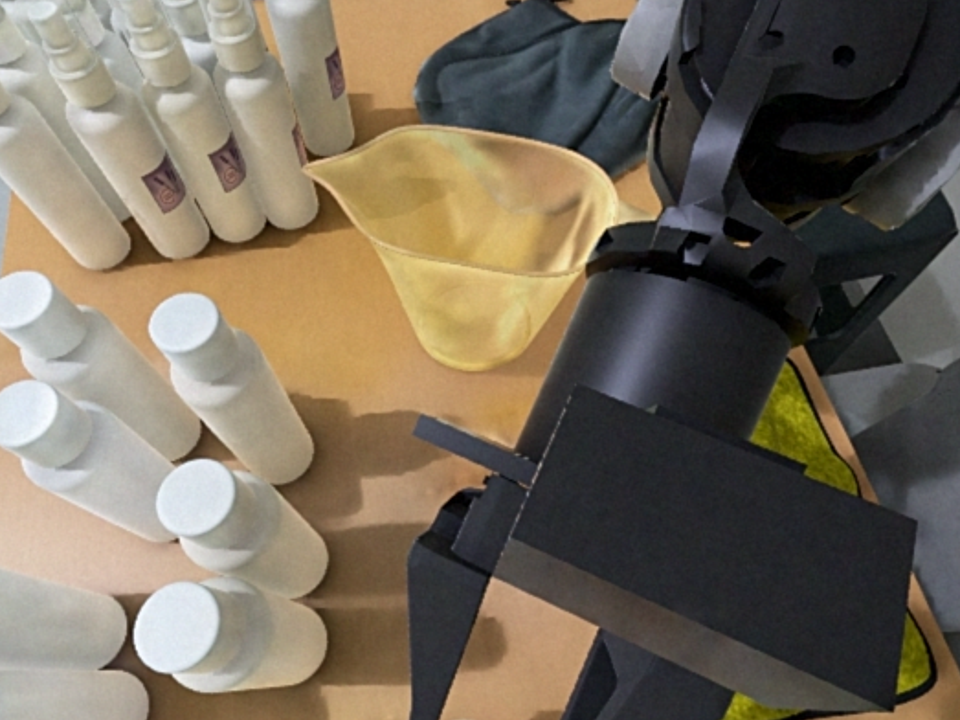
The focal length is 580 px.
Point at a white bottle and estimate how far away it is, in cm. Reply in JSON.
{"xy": [48, 627], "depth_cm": 23.5}
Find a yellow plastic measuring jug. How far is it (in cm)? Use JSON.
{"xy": [476, 252], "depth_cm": 36.0}
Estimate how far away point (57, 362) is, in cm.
23.5
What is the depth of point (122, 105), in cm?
29.3
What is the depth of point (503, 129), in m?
0.420
